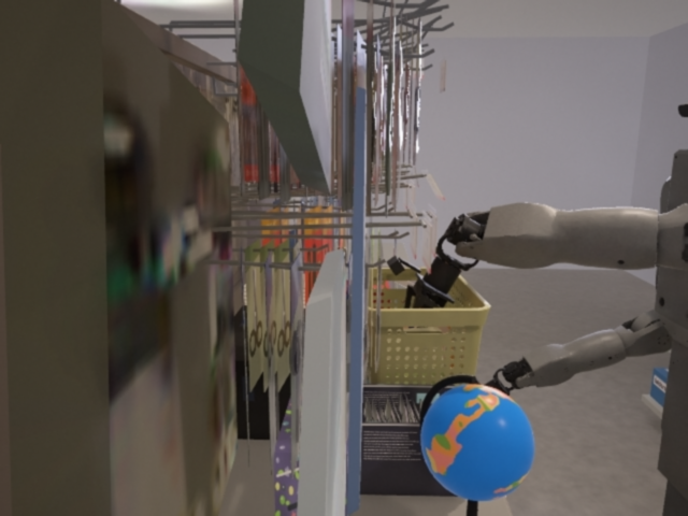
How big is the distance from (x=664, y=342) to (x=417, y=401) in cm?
108.6

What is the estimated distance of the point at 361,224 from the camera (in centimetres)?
33.6

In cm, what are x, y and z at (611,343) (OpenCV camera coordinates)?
(79.0, 25.3, 160.6)

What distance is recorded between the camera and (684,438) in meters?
1.409

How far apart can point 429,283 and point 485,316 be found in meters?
0.163

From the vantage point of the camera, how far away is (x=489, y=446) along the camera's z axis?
586 mm

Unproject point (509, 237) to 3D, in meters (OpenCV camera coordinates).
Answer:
(0.290, -0.037, 0.953)

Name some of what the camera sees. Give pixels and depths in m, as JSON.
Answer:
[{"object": "blue globe", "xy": [486, 423], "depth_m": 0.596}]

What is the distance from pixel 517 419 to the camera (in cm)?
60.9

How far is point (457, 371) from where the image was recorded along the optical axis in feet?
3.076

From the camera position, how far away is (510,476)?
0.591 meters

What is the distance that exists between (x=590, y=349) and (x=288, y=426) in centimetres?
117.7

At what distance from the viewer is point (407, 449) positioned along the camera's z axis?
773mm

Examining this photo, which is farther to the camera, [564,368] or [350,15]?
[564,368]

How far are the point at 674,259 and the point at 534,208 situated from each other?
233mm

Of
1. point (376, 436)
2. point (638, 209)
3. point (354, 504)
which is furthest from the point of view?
point (638, 209)

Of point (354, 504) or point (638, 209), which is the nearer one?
point (354, 504)

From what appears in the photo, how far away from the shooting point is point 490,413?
0.603m
